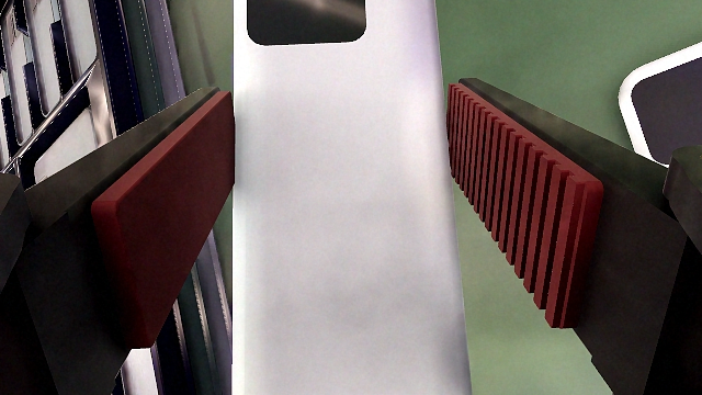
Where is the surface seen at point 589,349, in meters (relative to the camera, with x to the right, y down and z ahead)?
(0.030, 0.019, 0.061)

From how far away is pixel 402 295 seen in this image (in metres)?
0.112

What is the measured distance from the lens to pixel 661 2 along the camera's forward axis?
15.2 cm

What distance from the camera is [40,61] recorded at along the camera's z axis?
0.397 meters

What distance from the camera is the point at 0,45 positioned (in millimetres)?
446

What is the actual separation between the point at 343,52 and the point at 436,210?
0.155 ft

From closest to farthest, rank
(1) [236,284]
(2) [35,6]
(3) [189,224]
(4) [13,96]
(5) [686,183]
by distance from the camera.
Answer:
(5) [686,183]
(3) [189,224]
(1) [236,284]
(2) [35,6]
(4) [13,96]

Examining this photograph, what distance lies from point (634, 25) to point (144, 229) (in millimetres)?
163

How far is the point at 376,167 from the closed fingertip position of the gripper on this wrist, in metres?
0.015

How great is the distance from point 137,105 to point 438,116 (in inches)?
9.36

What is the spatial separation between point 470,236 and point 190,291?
7.07 inches

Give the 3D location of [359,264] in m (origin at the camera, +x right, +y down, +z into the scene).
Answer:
(0.002, 0.016, 0.113)

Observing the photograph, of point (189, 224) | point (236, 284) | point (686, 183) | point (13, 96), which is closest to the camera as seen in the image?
point (686, 183)

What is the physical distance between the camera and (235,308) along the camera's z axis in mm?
112

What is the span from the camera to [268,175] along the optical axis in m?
0.118

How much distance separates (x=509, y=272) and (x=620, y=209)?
0.141m

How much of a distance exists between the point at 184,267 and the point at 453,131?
0.232 ft

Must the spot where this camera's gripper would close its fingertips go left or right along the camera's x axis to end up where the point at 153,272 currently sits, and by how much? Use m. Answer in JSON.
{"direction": "left", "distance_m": 0.024}

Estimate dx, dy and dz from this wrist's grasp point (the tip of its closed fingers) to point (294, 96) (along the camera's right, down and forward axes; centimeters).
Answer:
(-1.2, -0.7, -0.3)

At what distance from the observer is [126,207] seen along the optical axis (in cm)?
5.8

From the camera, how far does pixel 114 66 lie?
298 mm

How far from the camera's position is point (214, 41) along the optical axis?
0.303 m

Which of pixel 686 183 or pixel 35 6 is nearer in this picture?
pixel 686 183

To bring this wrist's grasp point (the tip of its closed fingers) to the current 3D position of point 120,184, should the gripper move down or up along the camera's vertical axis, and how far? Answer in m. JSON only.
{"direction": "down", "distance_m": 0.017}

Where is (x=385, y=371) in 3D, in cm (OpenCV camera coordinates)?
(0.8, 3.9, 10.8)

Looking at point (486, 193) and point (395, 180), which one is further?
point (395, 180)

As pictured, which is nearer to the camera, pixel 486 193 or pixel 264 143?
pixel 486 193
